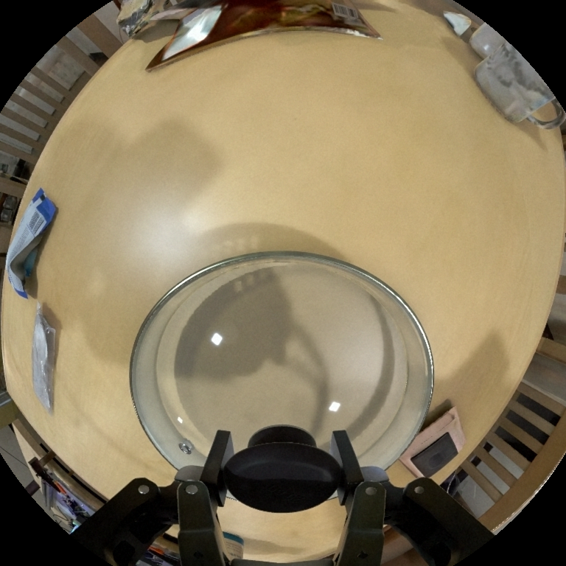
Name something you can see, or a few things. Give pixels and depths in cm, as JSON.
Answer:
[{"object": "clear glass lid", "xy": [289, 351], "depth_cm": 10.0}, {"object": "chair", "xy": [464, 463], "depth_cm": 29.2}, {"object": "plastic cutlery", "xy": [43, 351], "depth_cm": 15.0}]

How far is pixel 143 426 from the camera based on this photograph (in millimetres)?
119

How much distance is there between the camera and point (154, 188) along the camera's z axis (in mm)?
154

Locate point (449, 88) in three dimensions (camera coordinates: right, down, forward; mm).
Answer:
(193, -225, 142)

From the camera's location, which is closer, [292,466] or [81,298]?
[292,466]

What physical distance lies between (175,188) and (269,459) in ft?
0.60

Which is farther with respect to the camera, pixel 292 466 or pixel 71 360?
pixel 71 360

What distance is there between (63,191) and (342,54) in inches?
13.00

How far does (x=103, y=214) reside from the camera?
0.15m

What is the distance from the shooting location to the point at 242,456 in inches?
2.81

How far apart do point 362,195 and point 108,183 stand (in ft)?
0.73

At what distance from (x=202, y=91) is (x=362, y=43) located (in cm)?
18.7

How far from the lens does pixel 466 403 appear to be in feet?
0.55

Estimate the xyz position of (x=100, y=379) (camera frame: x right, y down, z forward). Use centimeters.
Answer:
(-18.8, 9.9, 16.7)

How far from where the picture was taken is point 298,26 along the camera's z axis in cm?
13.2

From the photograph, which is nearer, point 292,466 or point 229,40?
point 292,466

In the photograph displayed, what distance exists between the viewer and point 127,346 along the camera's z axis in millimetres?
163

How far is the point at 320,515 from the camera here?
181 millimetres
